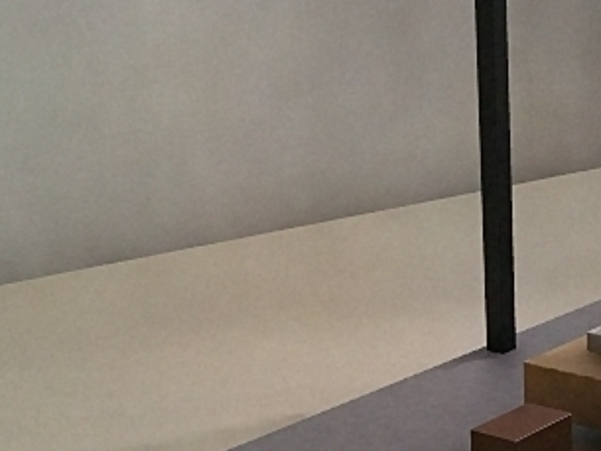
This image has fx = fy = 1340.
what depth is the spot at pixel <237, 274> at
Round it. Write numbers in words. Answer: sixty-eight centimetres
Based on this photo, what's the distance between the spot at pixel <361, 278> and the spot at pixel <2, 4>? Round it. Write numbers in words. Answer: twenty-two centimetres
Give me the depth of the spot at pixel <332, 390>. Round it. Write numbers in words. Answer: fifty centimetres
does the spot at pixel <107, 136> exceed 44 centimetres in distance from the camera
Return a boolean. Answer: true
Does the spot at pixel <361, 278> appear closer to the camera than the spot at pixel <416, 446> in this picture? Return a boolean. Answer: false
